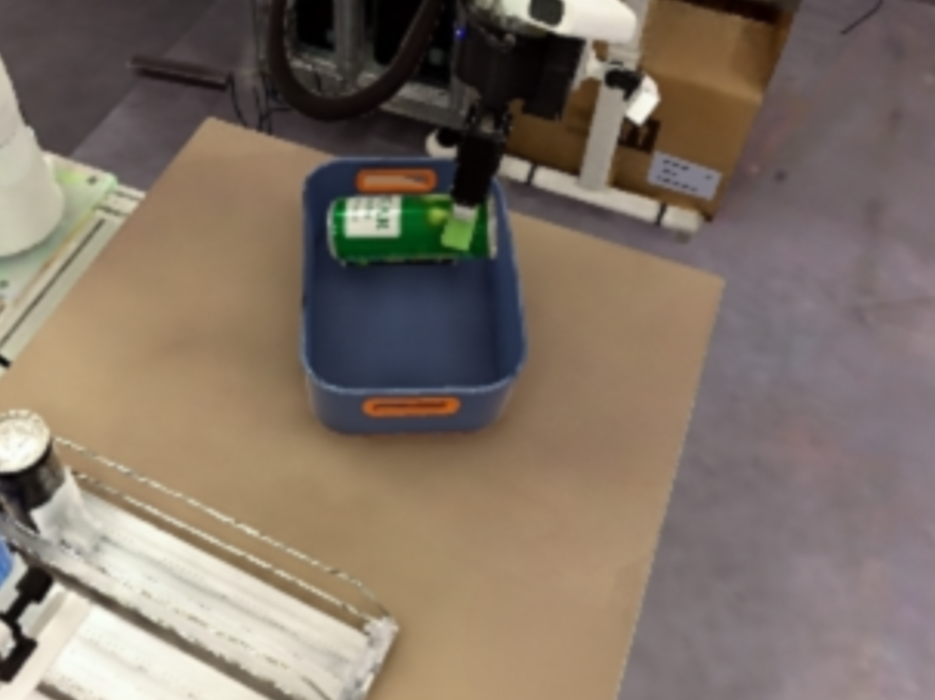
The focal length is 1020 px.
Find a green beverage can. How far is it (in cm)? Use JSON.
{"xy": [362, 232], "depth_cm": 80.3}
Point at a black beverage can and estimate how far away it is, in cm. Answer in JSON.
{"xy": [7, 457], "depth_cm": 74.8}
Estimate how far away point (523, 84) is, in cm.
73.7
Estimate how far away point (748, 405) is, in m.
2.017
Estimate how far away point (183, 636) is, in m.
0.761
